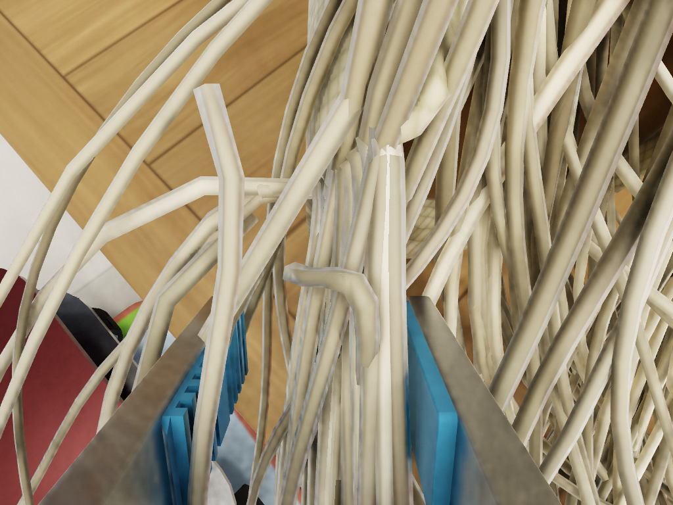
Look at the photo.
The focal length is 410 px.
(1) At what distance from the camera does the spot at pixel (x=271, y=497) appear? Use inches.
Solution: 23.9 in
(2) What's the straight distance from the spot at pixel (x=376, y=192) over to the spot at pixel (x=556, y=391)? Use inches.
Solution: 3.5 in
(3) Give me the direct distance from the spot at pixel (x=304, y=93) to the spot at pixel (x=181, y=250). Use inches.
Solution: 1.9 in
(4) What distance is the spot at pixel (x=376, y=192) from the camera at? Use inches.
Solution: 2.6 in
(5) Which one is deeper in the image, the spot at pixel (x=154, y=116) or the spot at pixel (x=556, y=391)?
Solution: The spot at pixel (x=154, y=116)
